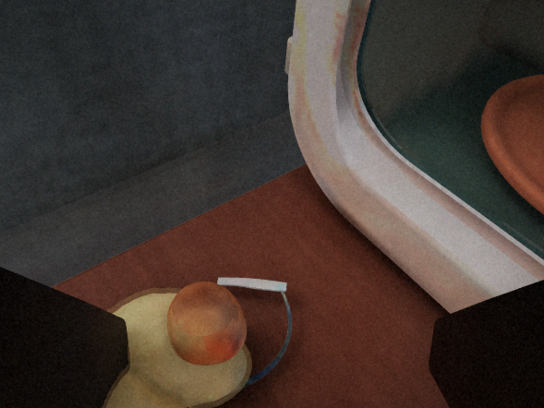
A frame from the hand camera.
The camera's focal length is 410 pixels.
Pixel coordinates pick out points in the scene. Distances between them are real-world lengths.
**Question:** how far is it the spot at (418, 307) to the spot at (162, 88)
**Answer:** 118 mm

**Question:** If you stretched a string from the spot at (198, 120) straight to the spot at (313, 223), how long would it be?
**Answer:** 71 mm

**Question:** distance camera the spot at (162, 88)
**Answer:** 153 mm

**Question:** So which is further, the spot at (198, 120) or the spot at (418, 307)?
**Answer:** the spot at (198, 120)

**Question:** Camera-to-spot at (313, 223) range?
**Answer:** 139 mm

**Question:** Is the spot at (316, 128) at less than 200 mm from the camera?
**Answer:** yes

**Question:** Not the pixel distance, the real one: how far is the spot at (266, 282) from the spot at (316, 128)?
**Answer:** 48 mm

**Question:** If I'm looking through this camera, how far away is the spot at (385, 196)?
**Answer:** 114 mm

